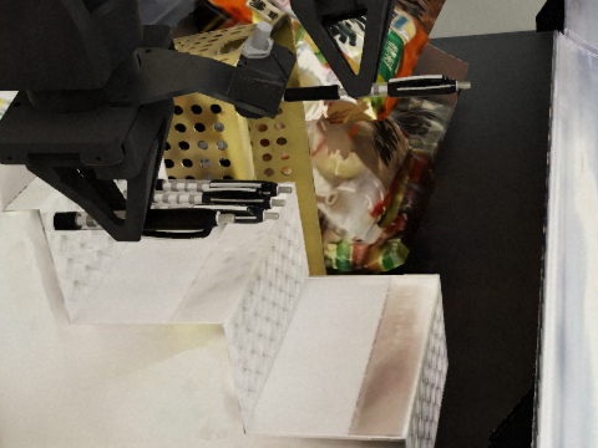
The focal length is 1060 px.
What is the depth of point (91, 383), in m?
0.621
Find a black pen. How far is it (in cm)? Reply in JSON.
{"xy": [419, 82], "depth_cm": 73.1}
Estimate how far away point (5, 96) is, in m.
0.719
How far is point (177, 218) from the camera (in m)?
0.566
